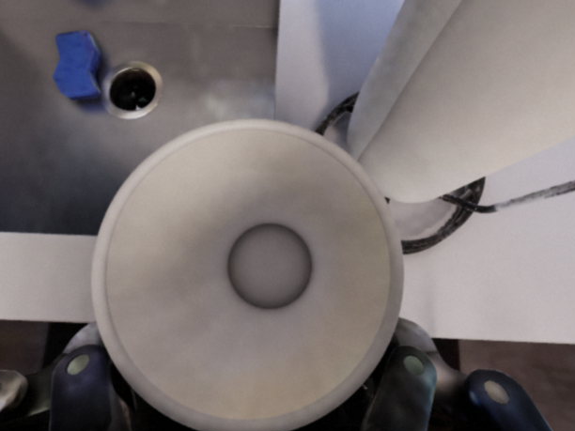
Relative to the camera, is the point at (131,13) nearer than the point at (271,316)? (Y/N)
N.
Let me know the depth of the point at (383,365).
Approximately 7.5 cm.
Could you work out the distance between the point at (271,421) and the black wire paper towel stand at (475,191)?
Best guess: 24.0 cm.
Not the pixel distance, the real one: how far is the point at (383,365) from the point at (271,316)?
~8.7 cm
Need depth of the black wire paper towel stand at (475,191) from the camera.
The black wire paper towel stand at (475,191) sits about 22.0 cm away.
Depth of the point at (507,66) from the viewer?
7.8 cm from the camera.
Quick check: how far is the point at (131,13) from the point at (149,223)?
They're about 57.6 cm apart.
